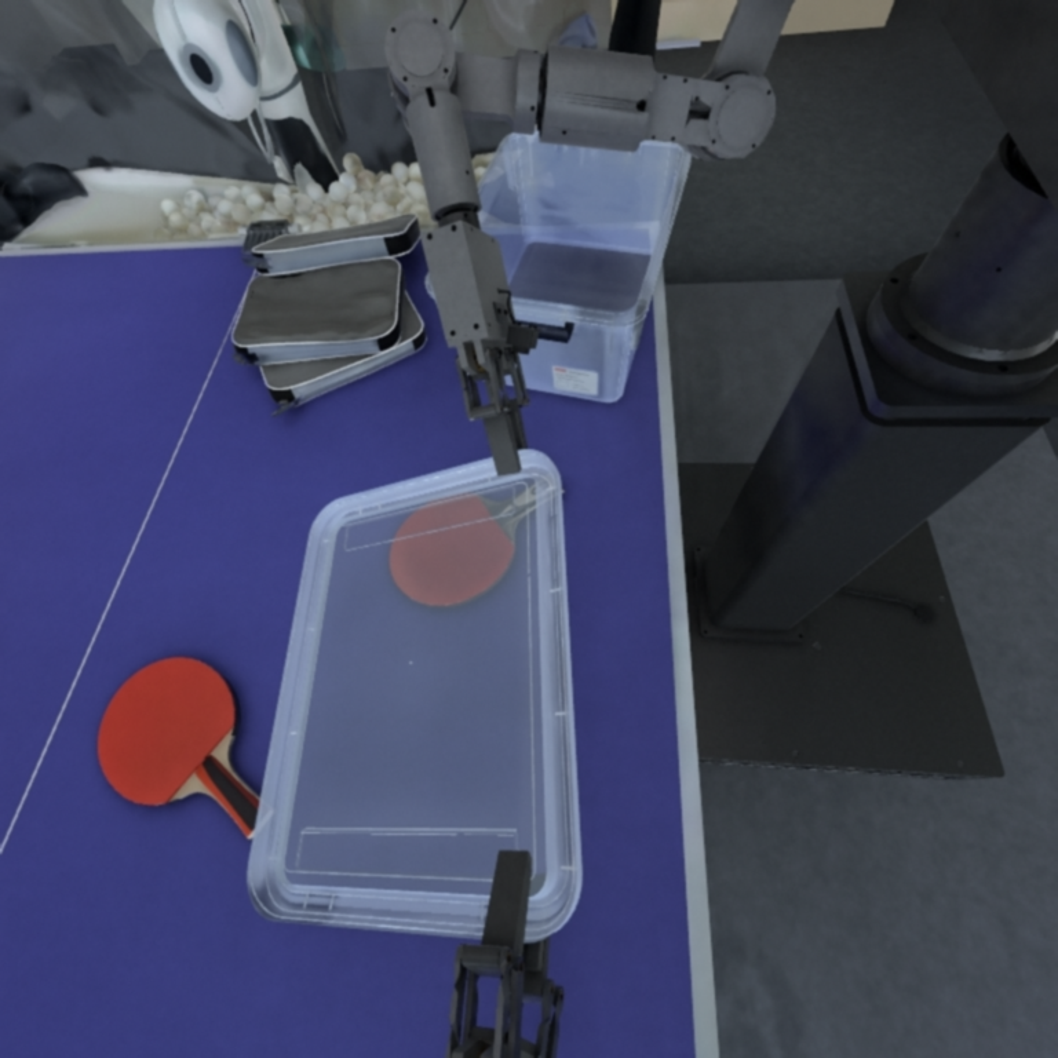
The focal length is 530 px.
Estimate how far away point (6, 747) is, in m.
0.637
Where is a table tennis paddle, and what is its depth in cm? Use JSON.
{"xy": [174, 745], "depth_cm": 60.4}
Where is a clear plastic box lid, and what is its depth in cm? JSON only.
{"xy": [473, 736], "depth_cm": 42.5}
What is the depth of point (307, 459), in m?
0.793
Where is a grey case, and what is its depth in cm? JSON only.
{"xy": [332, 303], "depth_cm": 86.3}
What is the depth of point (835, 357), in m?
0.476
